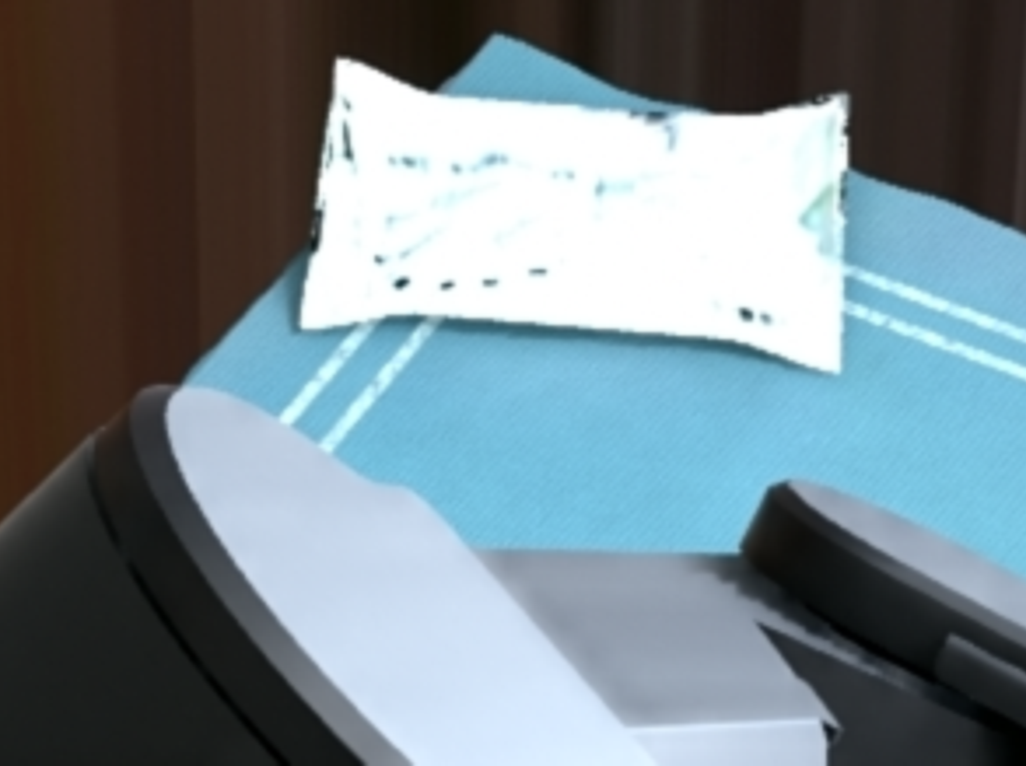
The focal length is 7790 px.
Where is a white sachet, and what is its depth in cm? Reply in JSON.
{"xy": [768, 208], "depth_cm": 218.6}
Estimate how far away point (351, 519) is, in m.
1.244
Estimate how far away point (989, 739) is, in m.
1.519
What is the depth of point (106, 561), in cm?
118.5
